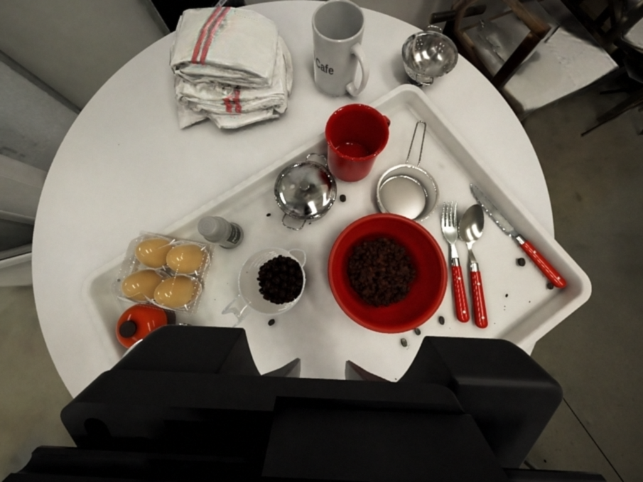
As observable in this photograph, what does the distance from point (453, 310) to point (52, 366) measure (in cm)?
172.1

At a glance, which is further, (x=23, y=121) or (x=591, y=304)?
(x=591, y=304)

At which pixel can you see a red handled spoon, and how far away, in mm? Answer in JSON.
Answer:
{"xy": [468, 225], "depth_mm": 342}

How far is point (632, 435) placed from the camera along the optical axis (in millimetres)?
909

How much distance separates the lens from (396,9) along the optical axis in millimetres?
811

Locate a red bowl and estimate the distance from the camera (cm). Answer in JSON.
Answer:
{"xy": [419, 253], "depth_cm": 31.2}

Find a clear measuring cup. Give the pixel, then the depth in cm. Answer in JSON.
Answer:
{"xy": [245, 302], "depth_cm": 24.6}

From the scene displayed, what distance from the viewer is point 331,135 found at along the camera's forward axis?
32.2 cm

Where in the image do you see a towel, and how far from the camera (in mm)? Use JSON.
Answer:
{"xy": [240, 46], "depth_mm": 323}

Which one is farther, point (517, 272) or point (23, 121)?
point (23, 121)

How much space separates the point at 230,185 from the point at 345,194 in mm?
207

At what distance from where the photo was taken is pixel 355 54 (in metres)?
0.32

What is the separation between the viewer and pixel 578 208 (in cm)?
110.0

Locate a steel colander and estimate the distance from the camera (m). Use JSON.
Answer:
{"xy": [429, 44], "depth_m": 0.389}

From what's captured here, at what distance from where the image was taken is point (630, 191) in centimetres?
111.3

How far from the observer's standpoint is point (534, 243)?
1.082 ft

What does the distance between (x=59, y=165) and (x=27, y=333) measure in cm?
131.2

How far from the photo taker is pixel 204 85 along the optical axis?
1.085 ft

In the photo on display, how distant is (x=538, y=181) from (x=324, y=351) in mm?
476

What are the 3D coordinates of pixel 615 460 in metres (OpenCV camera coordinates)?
(1.283, 0.957, 0.892)

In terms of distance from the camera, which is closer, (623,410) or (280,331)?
(280,331)

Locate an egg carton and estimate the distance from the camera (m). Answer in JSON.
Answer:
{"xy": [162, 284], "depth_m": 0.265}

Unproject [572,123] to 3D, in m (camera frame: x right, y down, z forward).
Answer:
(1.464, -0.682, 1.191)
